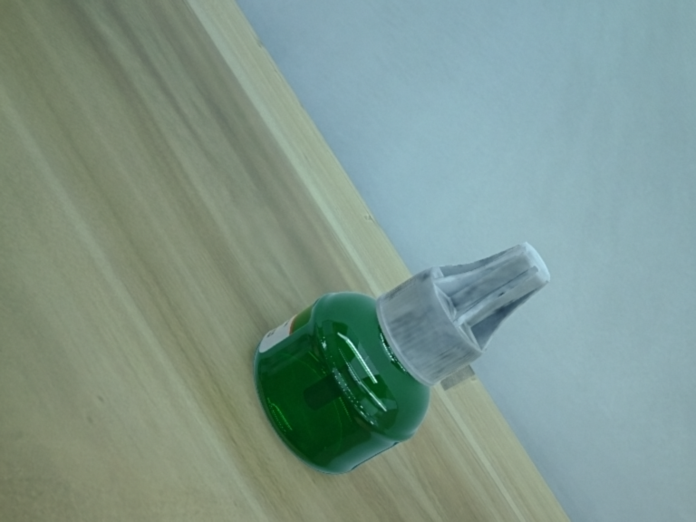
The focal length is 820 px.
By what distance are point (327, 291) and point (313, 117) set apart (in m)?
0.131

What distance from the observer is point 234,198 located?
0.271 meters

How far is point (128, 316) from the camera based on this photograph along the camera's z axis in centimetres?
19.3

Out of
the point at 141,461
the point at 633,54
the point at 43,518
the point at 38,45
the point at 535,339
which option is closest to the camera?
the point at 43,518

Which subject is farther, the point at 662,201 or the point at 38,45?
the point at 662,201

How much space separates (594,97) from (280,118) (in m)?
0.135

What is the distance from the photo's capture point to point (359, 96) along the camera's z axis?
15.14 inches

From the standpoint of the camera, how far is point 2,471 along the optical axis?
0.465 ft

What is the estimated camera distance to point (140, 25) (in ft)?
0.935

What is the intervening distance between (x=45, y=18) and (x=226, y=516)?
151 millimetres

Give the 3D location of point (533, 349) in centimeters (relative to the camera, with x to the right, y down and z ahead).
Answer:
(8.5, 4.0, 37.3)

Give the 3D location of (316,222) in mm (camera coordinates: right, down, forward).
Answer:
(-12, -15, 317)

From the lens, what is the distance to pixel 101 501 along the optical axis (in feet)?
0.511

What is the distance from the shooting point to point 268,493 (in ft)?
0.654

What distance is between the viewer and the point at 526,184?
36.4cm

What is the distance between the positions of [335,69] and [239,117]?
0.296 feet

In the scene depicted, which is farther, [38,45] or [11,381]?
[38,45]
